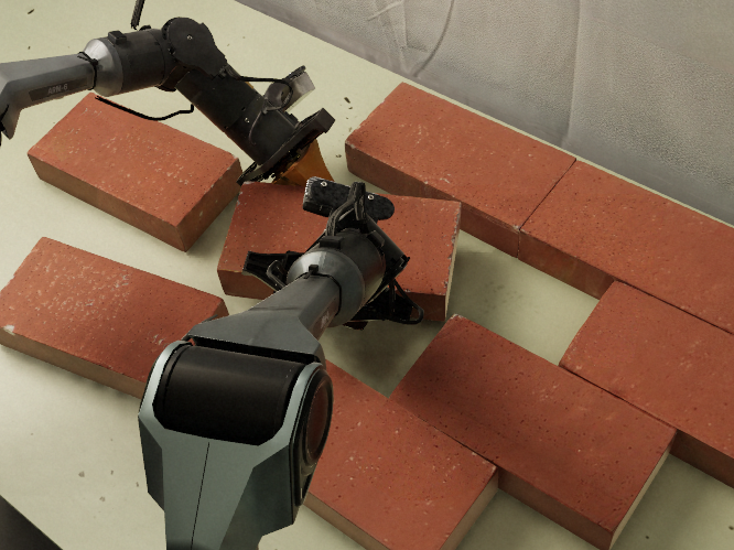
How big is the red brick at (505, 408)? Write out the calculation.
Physical size ≈ 23.9 cm
Edges: (420, 356), (644, 493)
Size in the image = √((644 − 420)² + (493 − 356)²) = 263 px
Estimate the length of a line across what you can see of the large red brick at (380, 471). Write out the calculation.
Physical size ≈ 12.7 cm
Edges: (342, 533), (416, 416)
Size in the image = √((416 − 342)² + (533 − 416)²) = 138 px
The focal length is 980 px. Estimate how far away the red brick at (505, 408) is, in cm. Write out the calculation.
Depth = focal length × physical size ÷ size in the image = 980 × 23.9 ÷ 263 = 89.1 cm
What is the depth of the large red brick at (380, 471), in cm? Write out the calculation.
Depth = focal length × physical size ÷ size in the image = 980 × 12.7 ÷ 138 = 90.2 cm
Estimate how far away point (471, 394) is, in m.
0.928
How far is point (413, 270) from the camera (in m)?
0.991
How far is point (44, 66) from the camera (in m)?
0.918
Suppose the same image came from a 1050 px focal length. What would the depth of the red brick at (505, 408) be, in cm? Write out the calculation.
Depth = focal length × physical size ÷ size in the image = 1050 × 23.9 ÷ 263 = 95.4 cm
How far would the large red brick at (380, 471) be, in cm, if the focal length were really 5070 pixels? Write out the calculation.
Depth = focal length × physical size ÷ size in the image = 5070 × 12.7 ÷ 138 = 466.6 cm
